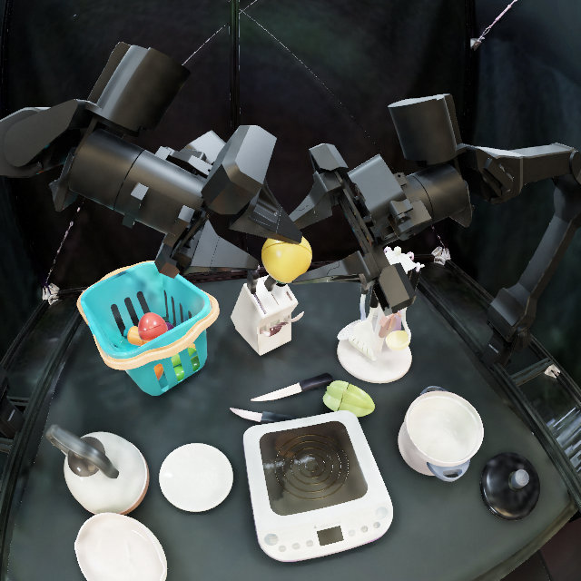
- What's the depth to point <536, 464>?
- roughly 0.266 m
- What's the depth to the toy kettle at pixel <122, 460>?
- roughly 0.262 m
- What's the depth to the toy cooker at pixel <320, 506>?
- roughly 0.252 m
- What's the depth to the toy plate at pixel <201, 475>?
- roughly 0.305 m
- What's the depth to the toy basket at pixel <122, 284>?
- roughly 0.489 m
